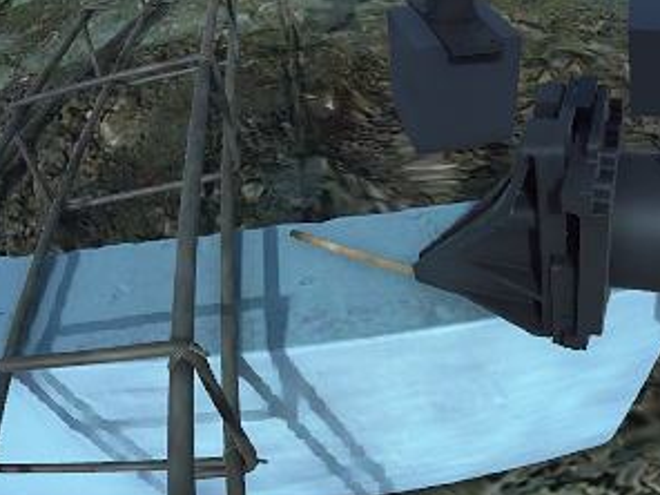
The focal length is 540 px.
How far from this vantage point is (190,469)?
0.455 ft

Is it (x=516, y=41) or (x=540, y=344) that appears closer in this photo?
(x=540, y=344)

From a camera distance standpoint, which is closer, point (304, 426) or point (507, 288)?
point (507, 288)

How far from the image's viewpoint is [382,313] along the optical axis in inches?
10.65

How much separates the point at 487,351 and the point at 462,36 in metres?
0.443

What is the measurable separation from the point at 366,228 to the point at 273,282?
0.220ft

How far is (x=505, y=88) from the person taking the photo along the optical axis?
646 millimetres

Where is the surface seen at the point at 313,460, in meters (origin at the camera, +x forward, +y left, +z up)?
(0.337, 0.012, -0.141)

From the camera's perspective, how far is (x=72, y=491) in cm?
35.8

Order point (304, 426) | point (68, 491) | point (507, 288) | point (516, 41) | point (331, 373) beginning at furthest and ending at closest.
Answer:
point (516, 41), point (68, 491), point (304, 426), point (331, 373), point (507, 288)

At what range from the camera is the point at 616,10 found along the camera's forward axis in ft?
3.281

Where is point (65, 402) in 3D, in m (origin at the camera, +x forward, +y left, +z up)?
(0.276, 0.151, -0.091)

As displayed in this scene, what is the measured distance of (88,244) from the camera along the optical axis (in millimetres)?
600

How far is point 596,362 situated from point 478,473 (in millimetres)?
144

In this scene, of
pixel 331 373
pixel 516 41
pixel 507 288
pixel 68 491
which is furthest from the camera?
pixel 516 41

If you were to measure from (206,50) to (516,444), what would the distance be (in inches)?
13.62

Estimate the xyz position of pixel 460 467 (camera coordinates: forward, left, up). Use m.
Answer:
(0.373, -0.095, -0.165)

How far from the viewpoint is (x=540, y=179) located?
177 millimetres

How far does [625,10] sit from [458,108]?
2.295ft

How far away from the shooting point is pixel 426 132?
2.230 feet

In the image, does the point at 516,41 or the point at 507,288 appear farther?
the point at 516,41

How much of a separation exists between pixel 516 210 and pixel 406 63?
1.632ft

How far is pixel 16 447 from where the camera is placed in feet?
1.022
